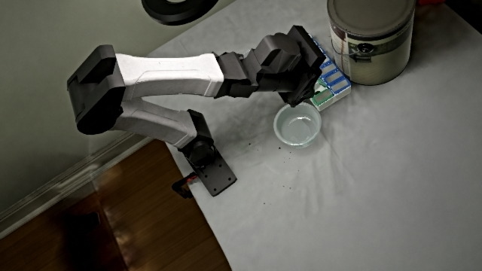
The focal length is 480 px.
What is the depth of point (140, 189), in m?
1.964
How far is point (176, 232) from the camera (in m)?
1.846
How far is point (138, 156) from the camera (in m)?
2.030
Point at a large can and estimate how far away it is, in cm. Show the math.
Location: (379, 60)
Edge pixels: (331, 42), (411, 42)
Size in the image = 411 - 331 = 80 px
Actual size ≈ 16.3 cm
Distance from the camera = focal length · actual size / size in the image = 480 · 16.3 / 80 = 97.8 cm
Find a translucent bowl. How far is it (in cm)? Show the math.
Location: (306, 116)
Edge pixels: (277, 113), (318, 134)
Size in the image = √((318 - 277)² + (134 - 113)²) = 46 px
Actual size ≈ 10.5 cm
Distance from the camera = focal length · actual size / size in the image = 480 · 10.5 / 46 = 109.6 cm
